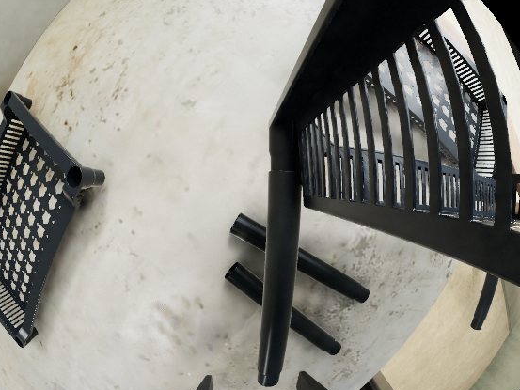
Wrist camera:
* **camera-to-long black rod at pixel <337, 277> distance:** 170 millimeters
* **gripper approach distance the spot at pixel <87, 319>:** 90 millimeters
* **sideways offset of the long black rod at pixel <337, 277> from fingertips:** right by 72 millimeters
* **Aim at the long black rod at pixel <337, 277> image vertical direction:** up
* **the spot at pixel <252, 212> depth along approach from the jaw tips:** 89 millimeters
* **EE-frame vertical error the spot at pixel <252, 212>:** up by 84 millimeters
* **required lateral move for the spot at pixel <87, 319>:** left
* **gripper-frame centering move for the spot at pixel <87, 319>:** left by 175 millimeters, down by 34 millimeters
